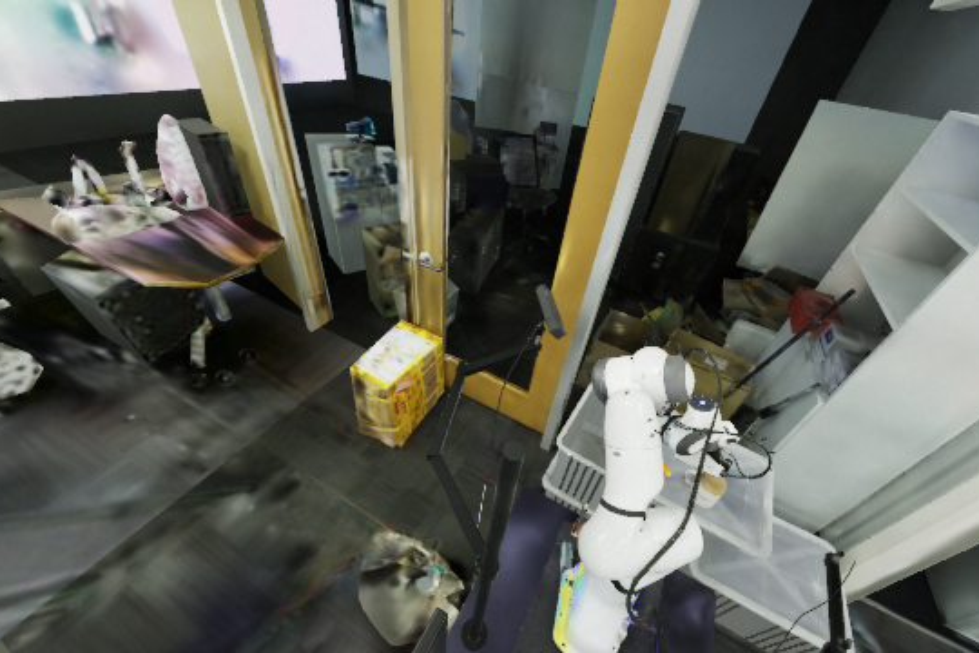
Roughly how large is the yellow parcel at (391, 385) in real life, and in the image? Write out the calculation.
Actual span: about 65.0 cm
Opposite edges: (359, 428), (432, 333)
Span in pixels = sqrt((432 - 359)^2 + (428 - 333)^2) = 120 px
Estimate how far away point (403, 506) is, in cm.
185.5
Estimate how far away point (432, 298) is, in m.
2.09
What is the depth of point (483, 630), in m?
0.92
